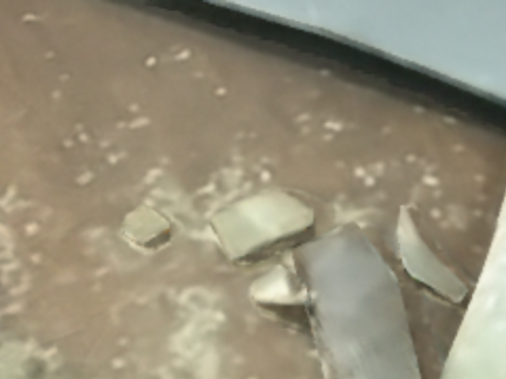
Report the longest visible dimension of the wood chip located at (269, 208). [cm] around 1.3 centimeters
